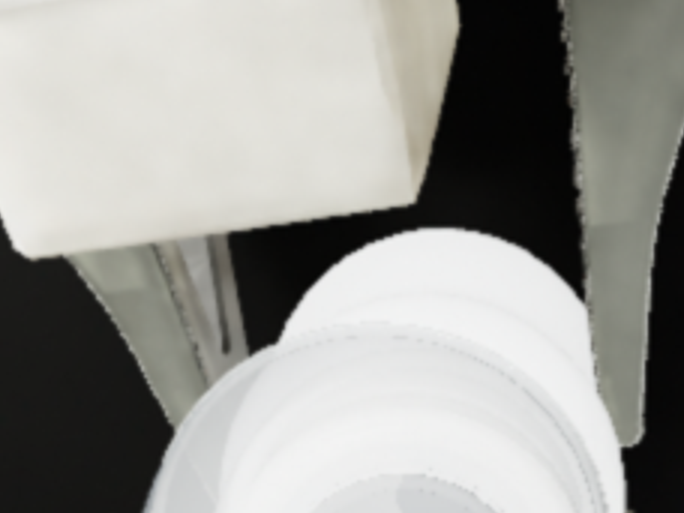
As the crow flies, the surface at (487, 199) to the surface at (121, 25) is 16 cm.
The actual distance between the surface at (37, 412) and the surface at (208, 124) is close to 18 cm.
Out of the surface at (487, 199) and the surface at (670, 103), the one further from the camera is the surface at (487, 199).
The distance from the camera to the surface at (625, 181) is 18 cm.
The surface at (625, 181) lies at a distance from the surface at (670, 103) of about 1 cm.
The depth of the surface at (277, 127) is 10 cm.
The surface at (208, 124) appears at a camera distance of 10 cm.
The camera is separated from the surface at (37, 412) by 27 cm.
